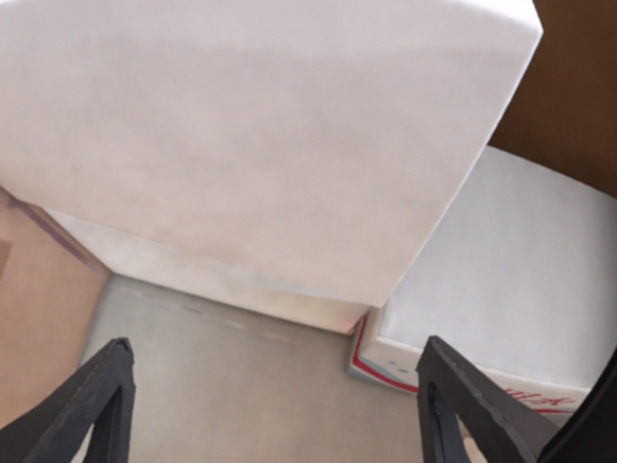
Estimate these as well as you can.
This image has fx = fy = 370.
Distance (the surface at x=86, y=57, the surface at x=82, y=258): 397 millimetres
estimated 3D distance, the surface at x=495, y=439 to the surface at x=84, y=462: 106 millimetres
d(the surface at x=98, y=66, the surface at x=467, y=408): 144 millimetres
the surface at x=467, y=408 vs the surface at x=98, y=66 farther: the surface at x=98, y=66
